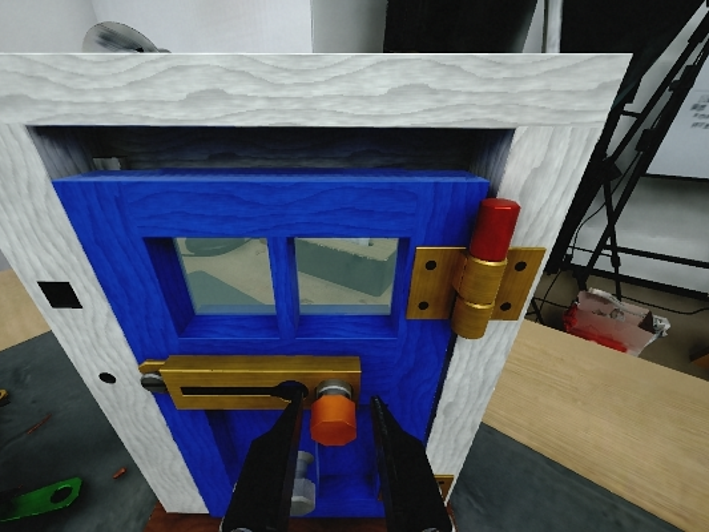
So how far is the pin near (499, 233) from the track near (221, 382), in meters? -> 0.137m.
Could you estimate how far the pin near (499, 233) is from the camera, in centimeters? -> 9.8cm.
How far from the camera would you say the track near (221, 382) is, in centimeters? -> 13.1cm.
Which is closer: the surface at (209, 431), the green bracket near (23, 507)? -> The surface at (209, 431).
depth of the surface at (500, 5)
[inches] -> 25.9in.
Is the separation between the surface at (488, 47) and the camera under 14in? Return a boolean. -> False
